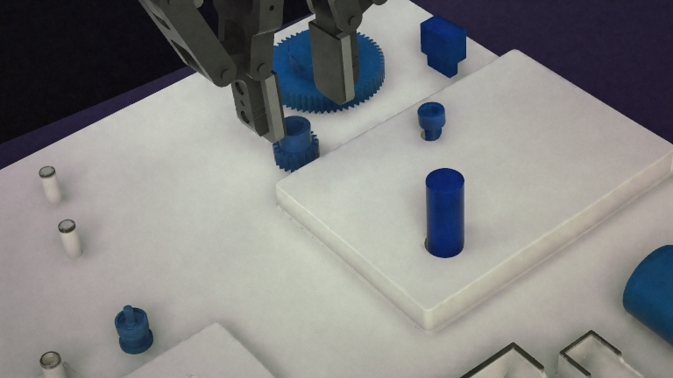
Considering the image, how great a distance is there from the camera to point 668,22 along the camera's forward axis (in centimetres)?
68.0

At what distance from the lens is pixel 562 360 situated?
491 mm

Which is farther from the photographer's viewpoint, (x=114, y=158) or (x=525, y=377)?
(x=114, y=158)

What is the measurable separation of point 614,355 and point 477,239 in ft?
0.264

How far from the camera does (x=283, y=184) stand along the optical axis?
57.3 centimetres

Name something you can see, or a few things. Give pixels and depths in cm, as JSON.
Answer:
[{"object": "medium blue peg", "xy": [448, 207], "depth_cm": 51.5}, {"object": "small blue cylinder", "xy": [431, 124], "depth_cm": 58.1}, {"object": "blue rectangular block", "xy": [452, 51], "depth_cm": 63.3}, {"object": "blue flanged cylinder", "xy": [138, 324], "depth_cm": 51.6}]

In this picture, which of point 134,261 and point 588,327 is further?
point 134,261

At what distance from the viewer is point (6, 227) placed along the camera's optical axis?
58.5 centimetres

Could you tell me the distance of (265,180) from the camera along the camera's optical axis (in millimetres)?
597

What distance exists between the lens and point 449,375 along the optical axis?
502 mm

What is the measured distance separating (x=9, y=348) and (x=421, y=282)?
174mm

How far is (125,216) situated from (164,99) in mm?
88

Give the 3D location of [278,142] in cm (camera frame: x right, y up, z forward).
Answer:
(-2.8, 2.2, 60.1)

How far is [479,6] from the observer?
703 millimetres

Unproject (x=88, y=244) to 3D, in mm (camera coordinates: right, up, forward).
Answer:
(-113, -25, 572)

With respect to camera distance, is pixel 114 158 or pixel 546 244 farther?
pixel 114 158

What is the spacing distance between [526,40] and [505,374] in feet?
0.795

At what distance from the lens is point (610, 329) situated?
0.514m
